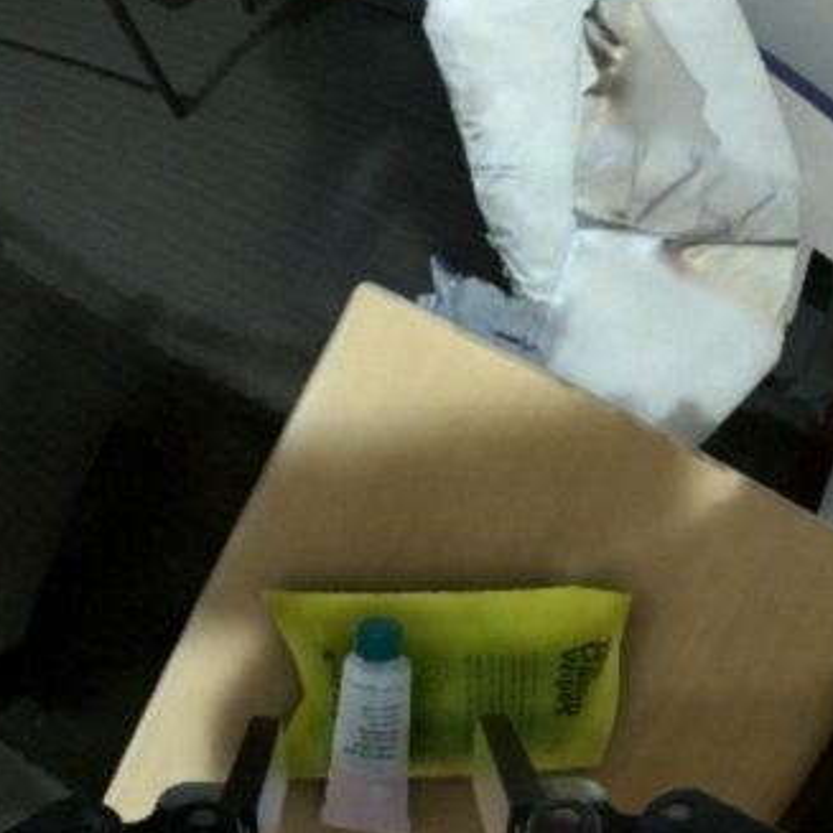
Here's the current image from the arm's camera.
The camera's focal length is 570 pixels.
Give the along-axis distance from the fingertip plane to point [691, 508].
3.1 cm
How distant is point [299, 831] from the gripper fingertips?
6.8 cm
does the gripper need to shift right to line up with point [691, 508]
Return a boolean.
true
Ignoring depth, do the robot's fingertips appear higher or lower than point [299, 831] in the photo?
higher
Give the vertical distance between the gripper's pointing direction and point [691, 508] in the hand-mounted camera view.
up: 4.9 cm
